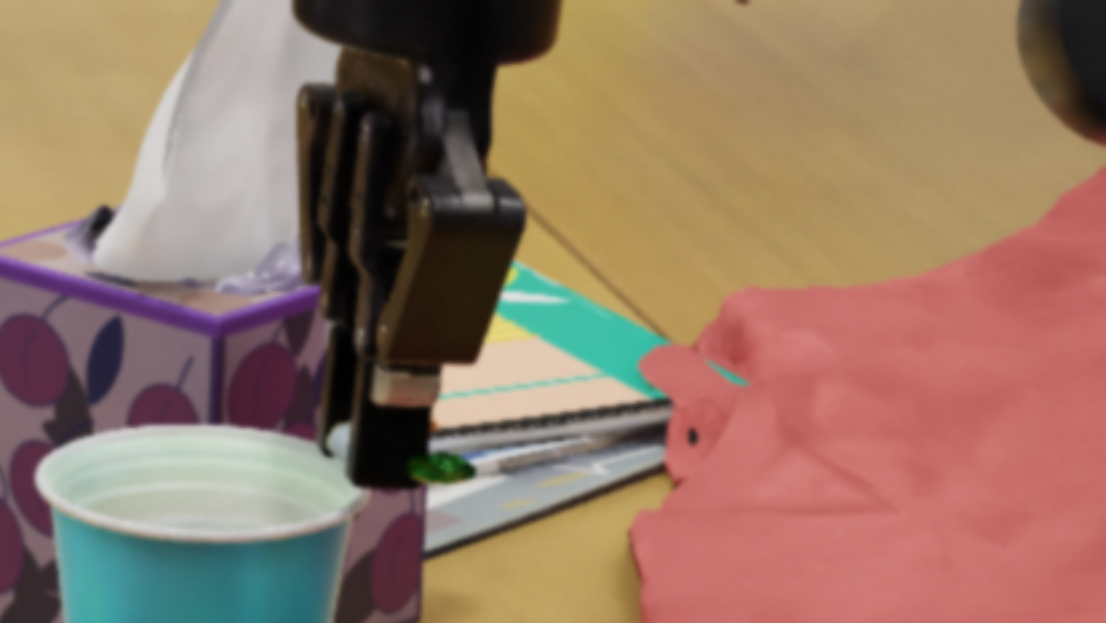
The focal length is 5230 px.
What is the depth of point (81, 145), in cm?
229.9
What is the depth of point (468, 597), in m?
1.768
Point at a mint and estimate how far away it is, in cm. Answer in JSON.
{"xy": [428, 466], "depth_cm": 146.7}
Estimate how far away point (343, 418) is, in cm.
149.5
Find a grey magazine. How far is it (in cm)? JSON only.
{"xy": [524, 485], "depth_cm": 186.8}
